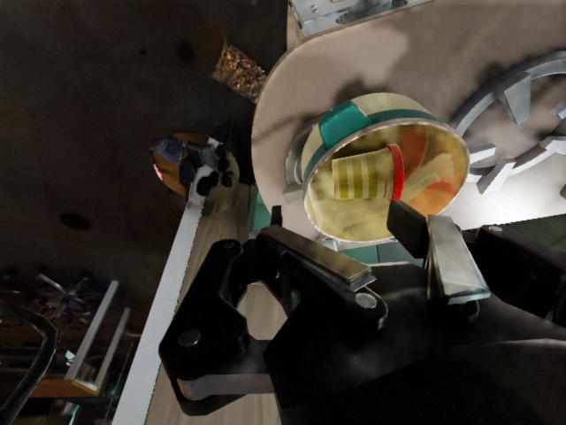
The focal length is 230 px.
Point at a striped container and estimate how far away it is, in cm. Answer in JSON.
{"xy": [361, 180], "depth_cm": 20.0}
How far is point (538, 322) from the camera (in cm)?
6.6
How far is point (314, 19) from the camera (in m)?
0.244
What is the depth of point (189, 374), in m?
0.061
